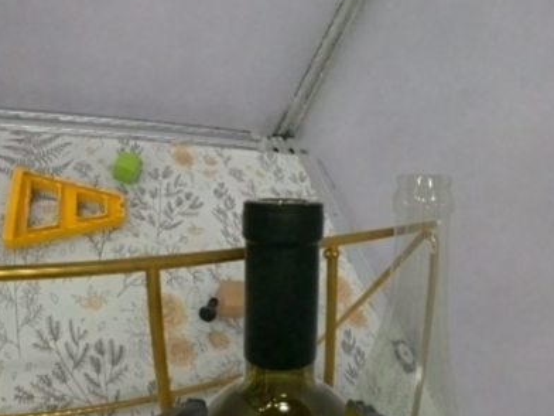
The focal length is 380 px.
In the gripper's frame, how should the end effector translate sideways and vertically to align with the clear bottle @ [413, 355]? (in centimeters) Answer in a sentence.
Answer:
The in-plane displacement from the gripper axis to the clear bottle @ [413, 355] amounts to 6.6cm to the right and 4.3cm down.
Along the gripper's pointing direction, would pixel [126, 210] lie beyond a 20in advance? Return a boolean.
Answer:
false
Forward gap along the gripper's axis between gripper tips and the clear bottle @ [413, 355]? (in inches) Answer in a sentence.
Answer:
Counting only the direction the gripper points, the clear bottle @ [413, 355] is ahead of the jaw tips by 2.0in.
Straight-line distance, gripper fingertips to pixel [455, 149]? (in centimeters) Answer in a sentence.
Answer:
The distance separating pixel [455, 149] from the fingertips is 35.1cm.
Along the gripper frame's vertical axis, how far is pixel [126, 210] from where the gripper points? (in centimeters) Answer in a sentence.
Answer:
The TCP, moving up or down in the gripper's frame to center on pixel [126, 210], needs to go 7.6cm down.
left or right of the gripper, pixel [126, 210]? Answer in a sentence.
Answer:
To center on pixel [126, 210], the arm must translate left.
